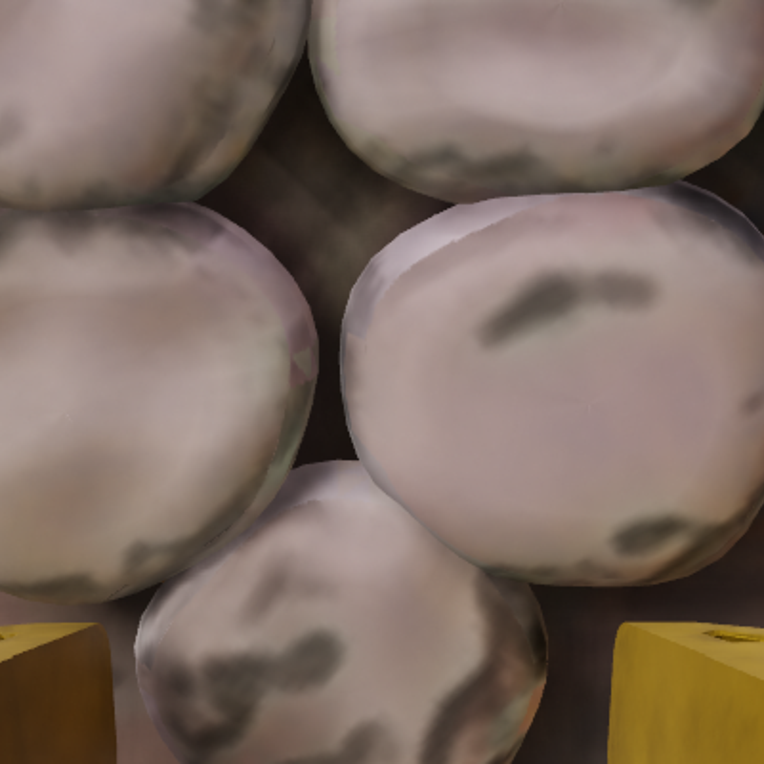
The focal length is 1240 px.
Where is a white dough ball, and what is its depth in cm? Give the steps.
Pixel: (547, 398)
Endpoints: (555, 194), (592, 586)
Size in pixels = sqrt((592 - 555)^2 + (586 - 194)^2) = 394 px
Real size ≈ 2.9 cm
Distance = focal length * real size / size in pixels = 1240 * 2.9 / 394 = 9.1 cm
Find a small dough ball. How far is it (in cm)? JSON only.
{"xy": [77, 444], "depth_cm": 8.8}
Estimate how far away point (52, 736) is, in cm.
7.8
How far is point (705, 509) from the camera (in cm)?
8.8
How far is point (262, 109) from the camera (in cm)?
8.5
